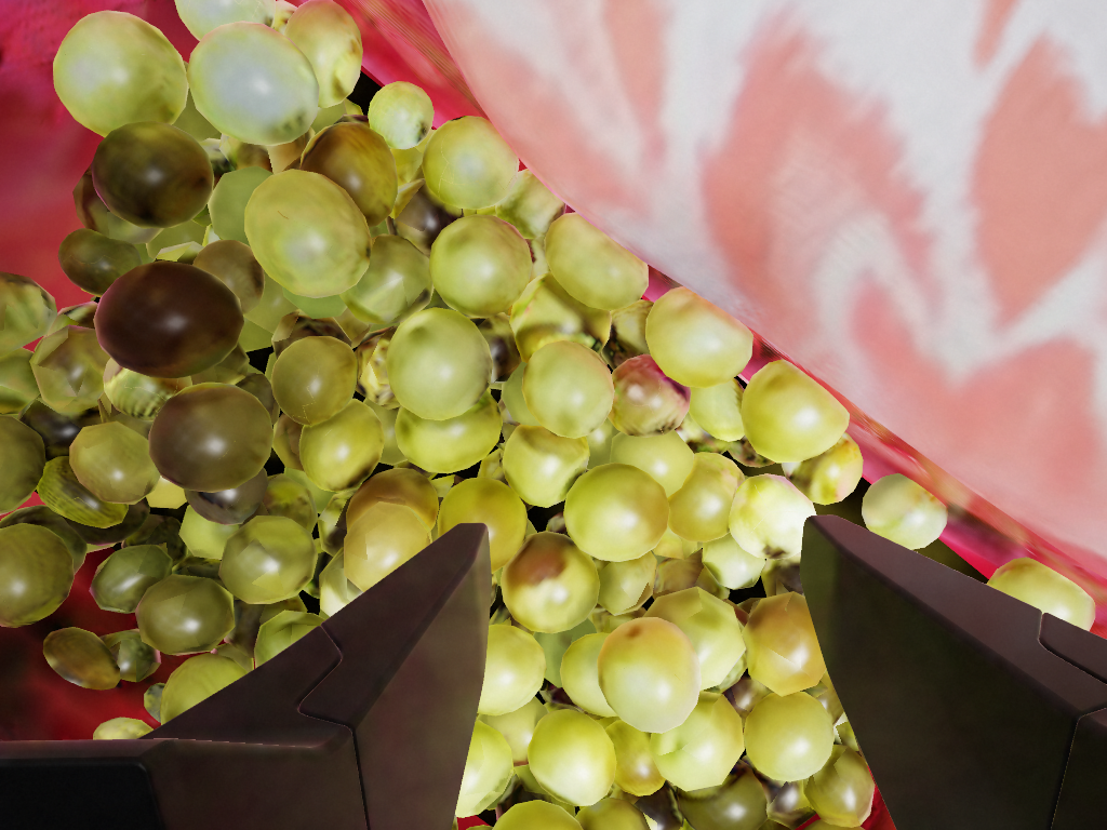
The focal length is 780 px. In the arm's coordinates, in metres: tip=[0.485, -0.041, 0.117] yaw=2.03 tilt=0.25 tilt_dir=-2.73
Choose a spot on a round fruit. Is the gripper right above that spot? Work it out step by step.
Round fruit: at (634, 679)
Spot straight below the gripper: (596, 423)
Gap right in the picture ≈ 0.006 m
Gap up in the picture ≈ -0.069 m
Picture right, in the arm's axes = (cos(yaw), sin(yaw)) = (cos(2.03), sin(2.03)) = (-0.443, 0.896)
Picture up, in the arm's axes = (-sin(yaw), cos(yaw)) = (-0.896, -0.443)
Move = gap right × picture right + gap up × picture up = 0.006 × (-0.443, 0.896) + (-0.069) × (-0.896, -0.443) = (0.059, 0.036) m
Target = tip + move = (0.485, -0.041) + (0.059, 0.036) = (0.544, -0.005) m
Length of the move = √(0.059² + 0.036²) = 0.069 m
Lined up (within 0.02 m)? 0.069 ≥ 0.02, so no
